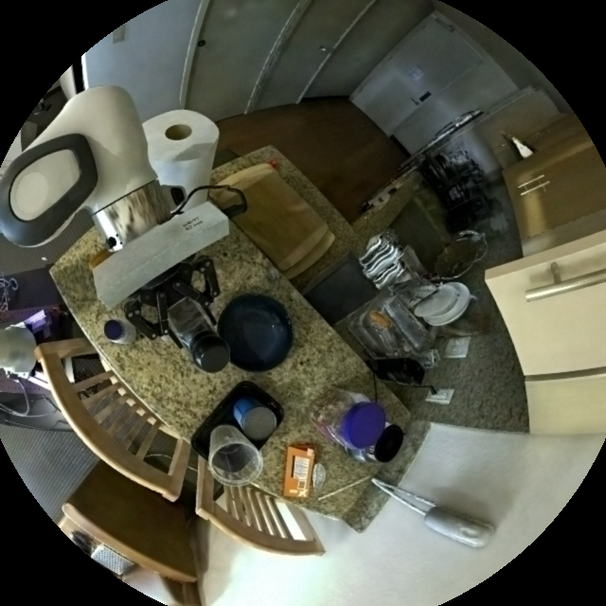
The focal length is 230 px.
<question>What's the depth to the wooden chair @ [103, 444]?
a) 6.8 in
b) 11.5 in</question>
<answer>b</answer>
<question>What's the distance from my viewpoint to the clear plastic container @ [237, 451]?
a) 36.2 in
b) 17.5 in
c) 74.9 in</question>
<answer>b</answer>
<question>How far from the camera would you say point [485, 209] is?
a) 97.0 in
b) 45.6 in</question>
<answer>b</answer>
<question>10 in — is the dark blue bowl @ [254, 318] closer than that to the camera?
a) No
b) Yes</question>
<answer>a</answer>
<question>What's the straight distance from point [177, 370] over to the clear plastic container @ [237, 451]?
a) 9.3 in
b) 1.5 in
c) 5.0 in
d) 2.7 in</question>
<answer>a</answer>
